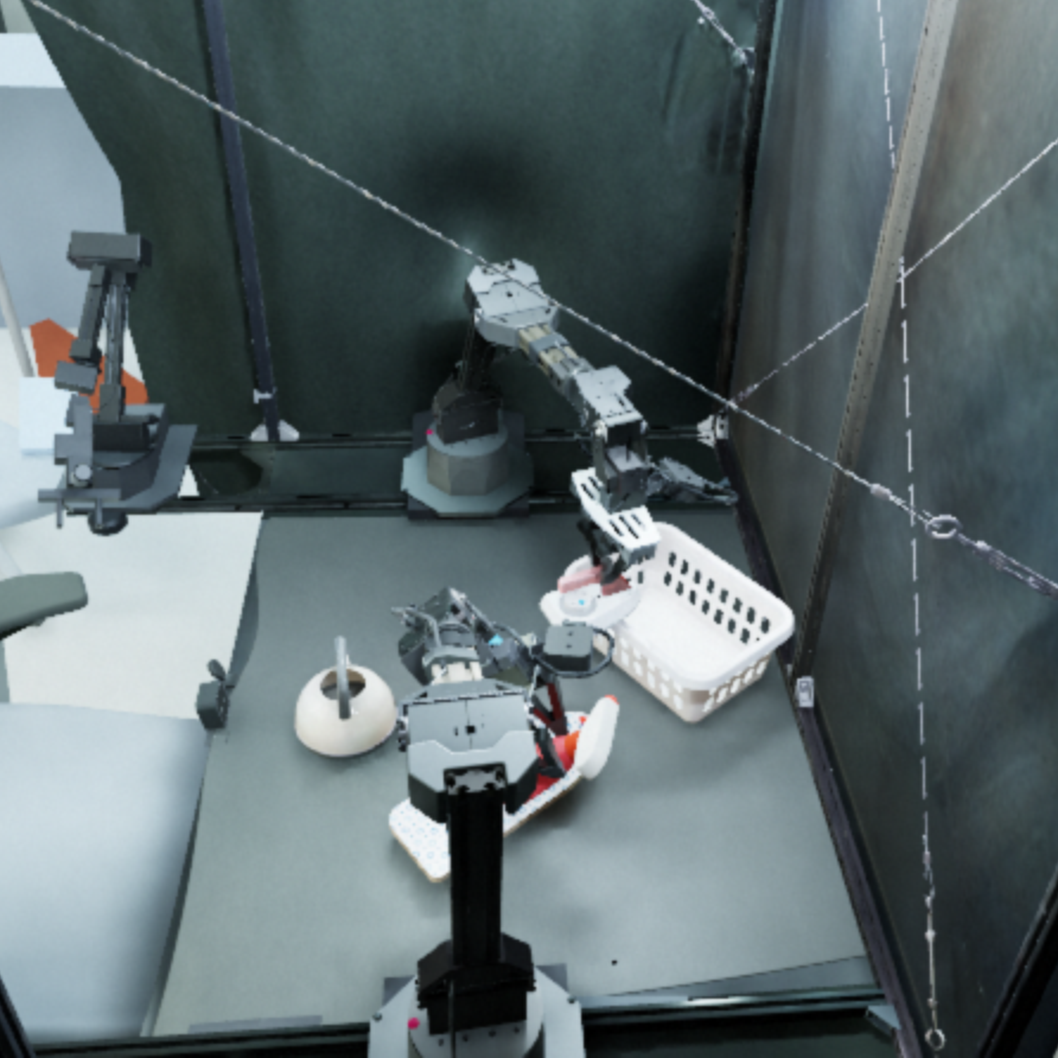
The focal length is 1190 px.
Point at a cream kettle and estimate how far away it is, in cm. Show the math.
Location: (354, 715)
Opposite edges: (301, 743), (377, 675)
Size in pixels = sqrt((377 - 301)**2 + (743 - 675)**2) = 102 px
True size ~ 12.0 cm
Depth = focal length * true size / size in pixels = 1190 * 12.0 / 102 = 140.0 cm
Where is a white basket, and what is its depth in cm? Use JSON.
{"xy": [693, 677], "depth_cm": 144.2}
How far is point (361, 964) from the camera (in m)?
1.240
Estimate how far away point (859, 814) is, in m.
1.378
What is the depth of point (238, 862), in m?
1.327
